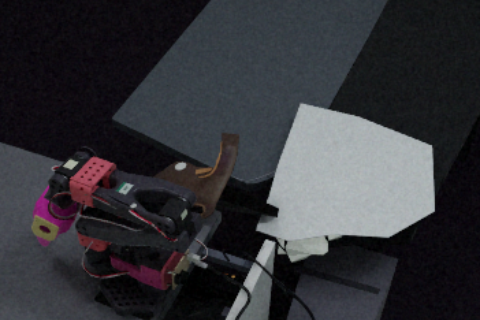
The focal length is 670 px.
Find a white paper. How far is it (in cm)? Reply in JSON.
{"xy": [293, 248], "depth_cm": 109.6}
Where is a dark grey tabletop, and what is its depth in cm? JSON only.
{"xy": [420, 80], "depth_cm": 152.4}
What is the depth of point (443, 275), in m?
1.940
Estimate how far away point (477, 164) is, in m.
2.303
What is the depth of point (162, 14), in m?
2.704
